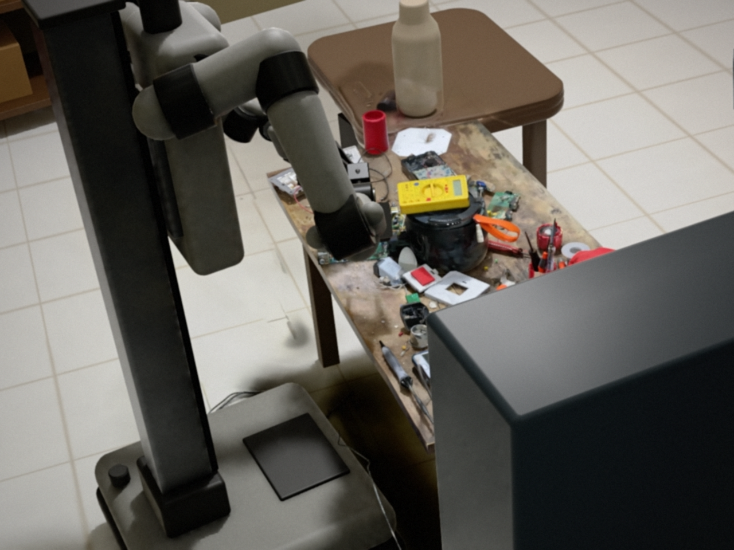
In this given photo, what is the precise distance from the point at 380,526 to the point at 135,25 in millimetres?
1022

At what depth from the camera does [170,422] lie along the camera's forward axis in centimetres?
216.7

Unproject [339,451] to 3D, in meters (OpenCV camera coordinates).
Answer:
(-0.055, 0.350, 2.428)

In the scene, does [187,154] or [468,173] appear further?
[468,173]

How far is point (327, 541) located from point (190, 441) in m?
0.315

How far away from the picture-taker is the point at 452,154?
2706mm

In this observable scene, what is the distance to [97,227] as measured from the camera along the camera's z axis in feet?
6.247

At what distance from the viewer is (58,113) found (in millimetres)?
1834

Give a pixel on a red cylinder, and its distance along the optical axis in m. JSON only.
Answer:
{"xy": [370, 131], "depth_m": 2.704}

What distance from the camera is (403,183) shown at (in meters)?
2.354

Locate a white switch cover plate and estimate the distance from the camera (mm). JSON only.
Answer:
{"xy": [444, 296], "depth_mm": 2270}

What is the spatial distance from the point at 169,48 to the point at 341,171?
12.38 inches

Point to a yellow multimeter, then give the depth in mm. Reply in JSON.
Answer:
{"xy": [426, 189], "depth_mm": 2339}

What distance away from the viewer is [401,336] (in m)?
2.199

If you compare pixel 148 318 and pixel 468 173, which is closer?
pixel 148 318

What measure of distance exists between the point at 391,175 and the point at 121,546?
0.959 metres

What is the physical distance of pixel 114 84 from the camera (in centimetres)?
179.9

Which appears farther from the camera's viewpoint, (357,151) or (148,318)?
(357,151)

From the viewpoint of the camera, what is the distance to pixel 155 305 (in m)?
2.028

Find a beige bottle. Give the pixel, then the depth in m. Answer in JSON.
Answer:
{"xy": [422, 61], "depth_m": 2.813}

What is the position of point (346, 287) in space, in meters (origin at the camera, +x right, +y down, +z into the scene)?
(-0.040, 0.024, 2.335)
